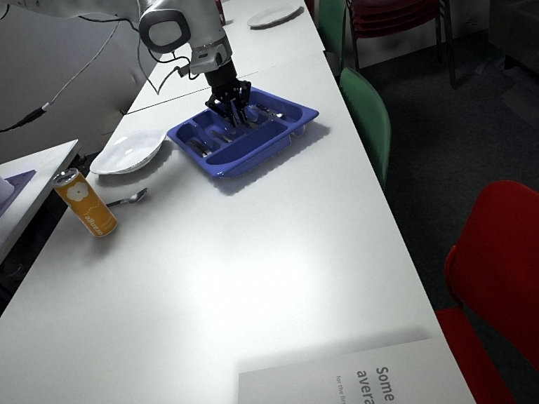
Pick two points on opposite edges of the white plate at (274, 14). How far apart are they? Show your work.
True size: about 25.6 cm
Edges: (247, 23), (300, 6)
Size in pixels = sqrt((300 - 247)^2 + (23 - 6)^2) = 56 px
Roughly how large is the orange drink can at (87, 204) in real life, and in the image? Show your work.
True size: about 15.5 cm
Edges: (60, 173), (110, 232)
Size in pixels = sqrt((110 - 60)^2 + (232 - 173)^2) = 77 px
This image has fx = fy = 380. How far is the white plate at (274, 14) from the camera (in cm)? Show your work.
Distance from the camera = focal length * true size / size in pixels = 380 * 25.6 / 56 = 173.7 cm
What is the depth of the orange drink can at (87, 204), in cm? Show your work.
Distance from the camera = focal length * true size / size in pixels = 380 * 15.5 / 77 = 76.5 cm
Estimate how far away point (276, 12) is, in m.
1.804
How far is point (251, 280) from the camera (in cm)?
59.4
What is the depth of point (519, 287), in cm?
57.4
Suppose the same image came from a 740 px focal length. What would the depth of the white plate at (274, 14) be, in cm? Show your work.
Distance from the camera = focal length * true size / size in pixels = 740 * 25.6 / 56 = 338.3 cm
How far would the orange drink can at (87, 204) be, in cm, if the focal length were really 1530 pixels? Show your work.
Distance from the camera = focal length * true size / size in pixels = 1530 * 15.5 / 77 = 308.0 cm
